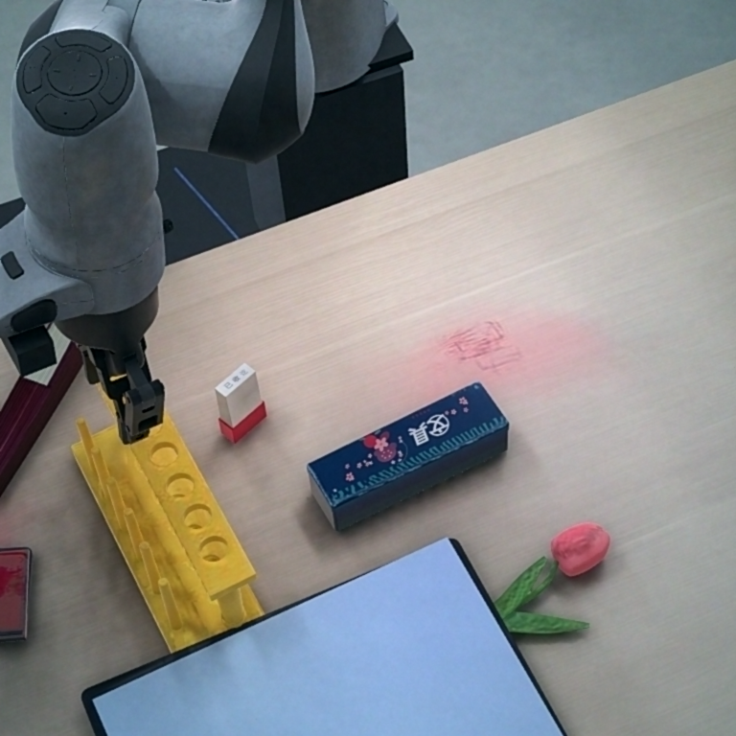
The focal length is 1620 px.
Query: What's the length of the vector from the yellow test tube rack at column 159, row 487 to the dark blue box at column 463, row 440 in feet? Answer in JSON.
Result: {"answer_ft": 0.8}
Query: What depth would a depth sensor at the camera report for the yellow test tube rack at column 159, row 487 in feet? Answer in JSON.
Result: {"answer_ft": 4.0}
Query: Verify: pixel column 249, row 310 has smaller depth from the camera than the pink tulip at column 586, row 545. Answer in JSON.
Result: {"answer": false}
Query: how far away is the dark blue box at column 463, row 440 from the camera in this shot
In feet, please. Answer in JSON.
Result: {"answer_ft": 4.2}
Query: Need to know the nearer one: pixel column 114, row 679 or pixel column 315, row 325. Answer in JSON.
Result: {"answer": "pixel column 114, row 679"}
